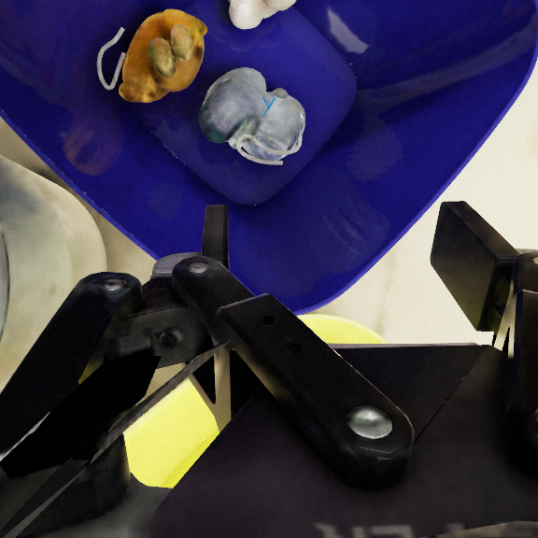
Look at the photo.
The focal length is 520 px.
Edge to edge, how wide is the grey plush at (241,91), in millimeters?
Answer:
Best guess: 52 mm.
